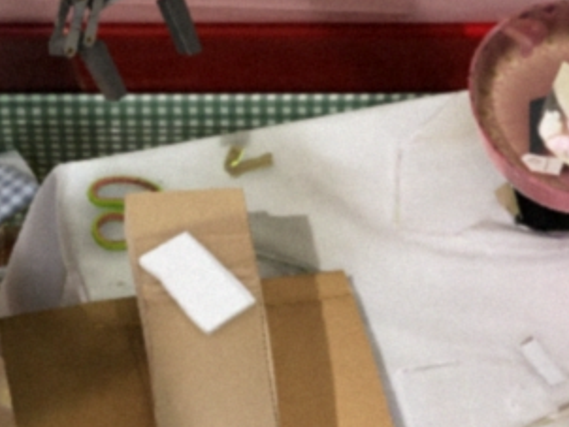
- quick check: the spot at pixel column 270, row 281 or the spot at pixel column 274, row 110 closer to cam?
- the spot at pixel column 270, row 281
- Report the depth value at the long cardboard box at pixel column 196, row 367.
- ~1.90 metres
- 2 metres — is the spot at pixel column 436, row 83 closer than that to the camera?
- no
- So how far away from us is the spot at pixel column 170, row 258 in this picture?
- ~1.96 metres
